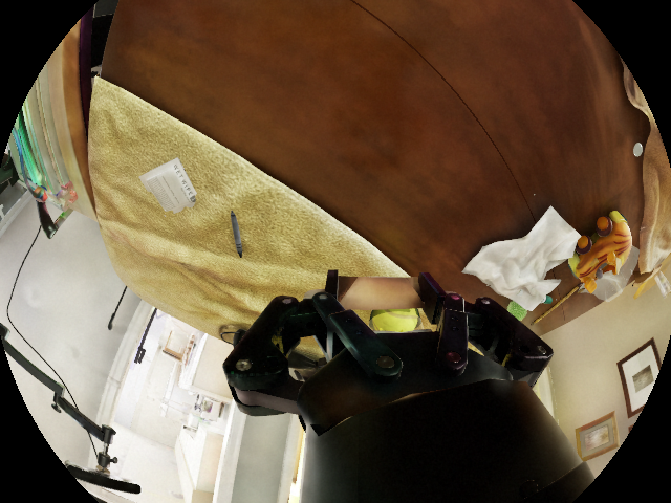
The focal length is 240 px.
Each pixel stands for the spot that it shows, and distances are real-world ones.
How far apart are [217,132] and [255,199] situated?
0.077 meters

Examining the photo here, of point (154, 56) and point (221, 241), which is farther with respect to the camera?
point (221, 241)

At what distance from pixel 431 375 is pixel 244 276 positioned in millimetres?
302

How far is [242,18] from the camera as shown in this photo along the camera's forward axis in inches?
4.11

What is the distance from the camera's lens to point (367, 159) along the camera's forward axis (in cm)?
19.3

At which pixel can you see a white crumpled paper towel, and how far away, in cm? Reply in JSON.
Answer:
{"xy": [527, 267], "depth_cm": 24.8}

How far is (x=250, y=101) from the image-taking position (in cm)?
15.8

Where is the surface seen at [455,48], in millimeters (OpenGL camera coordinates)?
(86, 145, -111)

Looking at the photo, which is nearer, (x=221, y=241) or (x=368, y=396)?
(x=368, y=396)

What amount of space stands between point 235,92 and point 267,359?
0.193 meters

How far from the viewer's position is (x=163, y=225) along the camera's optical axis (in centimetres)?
26.9

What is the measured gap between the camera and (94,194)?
22.9 centimetres

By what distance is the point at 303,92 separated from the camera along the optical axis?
153mm

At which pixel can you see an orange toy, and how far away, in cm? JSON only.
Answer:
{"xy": [603, 257], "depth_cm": 17.1}

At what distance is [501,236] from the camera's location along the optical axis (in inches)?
9.29

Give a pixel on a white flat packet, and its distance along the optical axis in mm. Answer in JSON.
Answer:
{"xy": [172, 179], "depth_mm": 209}

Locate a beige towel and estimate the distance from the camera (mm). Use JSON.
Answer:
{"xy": [226, 286], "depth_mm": 350}

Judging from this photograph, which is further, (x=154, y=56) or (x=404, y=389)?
(x=154, y=56)

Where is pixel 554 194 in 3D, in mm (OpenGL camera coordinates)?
(242, 63, -179)

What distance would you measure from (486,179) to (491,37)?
5.17 inches

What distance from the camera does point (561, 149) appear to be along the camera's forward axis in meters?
0.142
